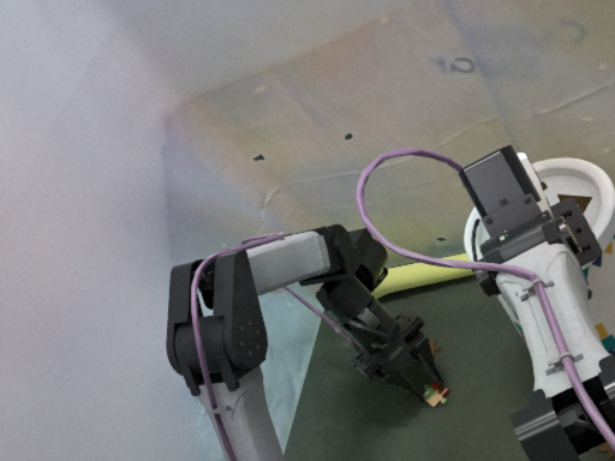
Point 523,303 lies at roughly 0.778 m from the camera.
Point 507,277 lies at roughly 0.814 m from the camera.
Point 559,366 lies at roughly 0.696 m from the camera.
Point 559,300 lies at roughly 0.755 m from the camera.
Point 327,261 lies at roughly 1.251 m from the camera.
